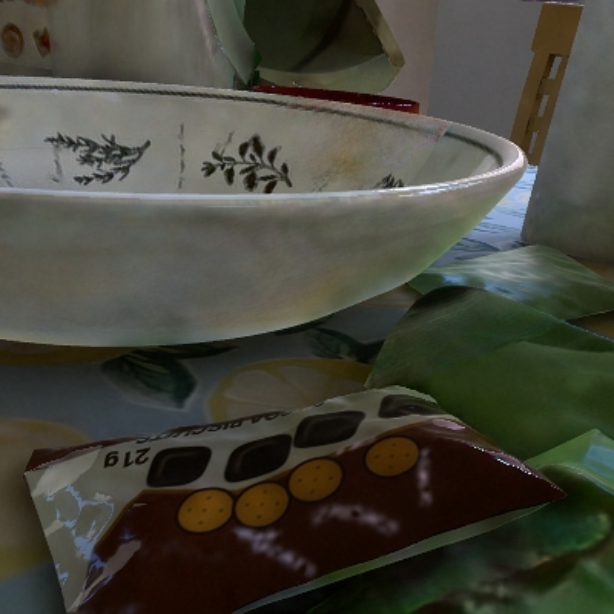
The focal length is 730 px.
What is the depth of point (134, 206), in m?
0.166
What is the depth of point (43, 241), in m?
0.170
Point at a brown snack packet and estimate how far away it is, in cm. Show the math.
Position in the image: (366, 485)
Opposite edges: (49, 547), (524, 462)
Size in pixels = √((524 − 49)² + (547 − 462)²) = 483 px
Physical size ≈ 9.8 cm
Depth = focal length × physical size / size in pixels = 730 × 9.8 / 483 = 14.8 cm
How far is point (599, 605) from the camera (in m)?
0.119
